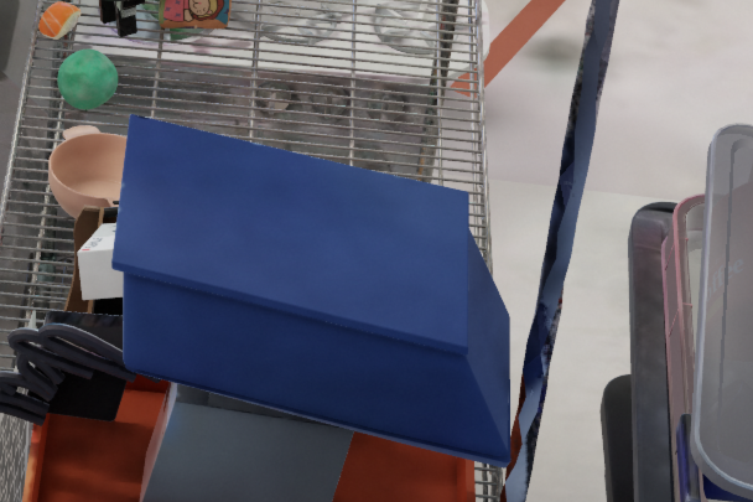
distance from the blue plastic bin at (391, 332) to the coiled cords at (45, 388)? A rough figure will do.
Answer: 37 centimetres
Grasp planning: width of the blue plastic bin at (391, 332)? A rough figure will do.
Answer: 22 centimetres
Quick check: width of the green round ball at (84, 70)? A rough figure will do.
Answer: 7 centimetres
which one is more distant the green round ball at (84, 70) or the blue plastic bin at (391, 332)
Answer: the green round ball
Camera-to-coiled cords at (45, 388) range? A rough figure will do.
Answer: 271 centimetres
